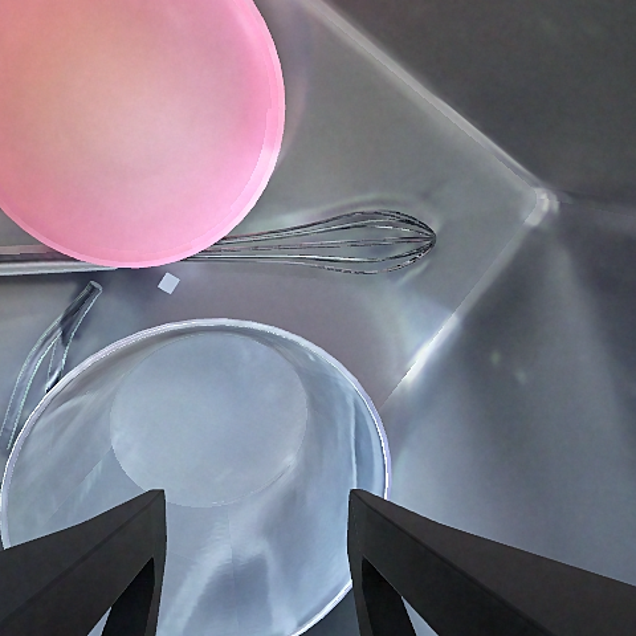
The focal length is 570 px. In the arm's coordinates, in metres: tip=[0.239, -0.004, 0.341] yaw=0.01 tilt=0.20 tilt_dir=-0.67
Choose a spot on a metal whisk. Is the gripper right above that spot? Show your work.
Metal whisk: at (432, 240)
Going straight down, the gripper lands at: (185, 230)
Gap right in the picture ≈ 0.181 m
Gap up in the picture ≈ -0.015 m
Picture right, in the arm's axes = (cos(yaw), sin(yaw)) = (cos(0.01), sin(0.01)) = (1.000, 0.010)
Picture up, in the arm's axes = (-sin(yaw), cos(yaw)) = (-0.010, 1.000)
Move = gap right × picture right + gap up × picture up = 0.181 × (1.000, 0.010) + (-0.015) × (-0.010, 1.000) = (0.181, -0.013) m
New position = tip + move = (0.239, -0.004) + (0.181, -0.013) = (0.420, -0.017) m
Length of the move = √(0.181² + (-0.013)²) = 0.181 m
Lined up (within 0.02 m)? 0.181 ≥ 0.02, so no
